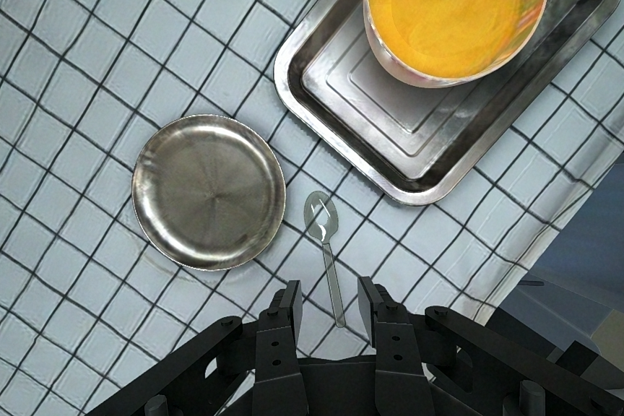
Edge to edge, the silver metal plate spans 139 millimeters.
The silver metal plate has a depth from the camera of 234 millimeters.
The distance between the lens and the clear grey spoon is 234 millimeters.
